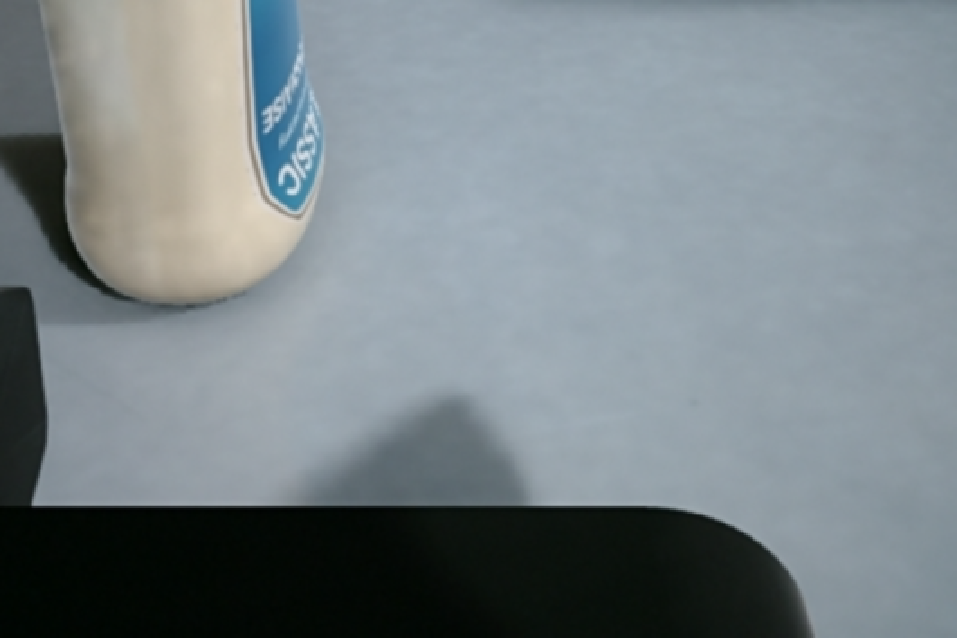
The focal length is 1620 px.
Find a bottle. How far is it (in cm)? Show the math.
Location: (175, 190)
Opposite edges: (46, 44), (298, 8)
Apparent span = √((298 - 46)² + (44 - 8)²) = 255 px
Real span ≈ 4.3 cm
Distance = focal length · real span / apparent span = 1620 · 4.3 / 255 = 27.3 cm
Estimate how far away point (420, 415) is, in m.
0.258
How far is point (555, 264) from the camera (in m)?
0.290
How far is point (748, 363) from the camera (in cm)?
26.7
